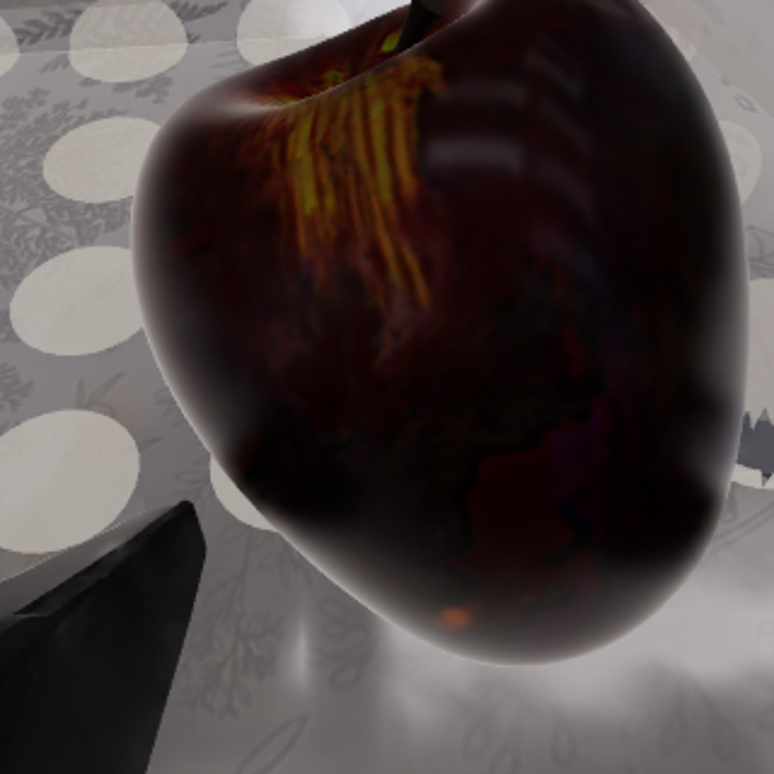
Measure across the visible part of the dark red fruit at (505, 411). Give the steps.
True size ≈ 8.3 cm
Endpoints: (351, 29), (602, 648)
Size in the image = √((602 - 351)² + (648 - 29)²) = 668 px
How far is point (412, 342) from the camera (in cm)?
9.7
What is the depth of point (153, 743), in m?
0.14
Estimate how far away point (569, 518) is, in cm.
10.6
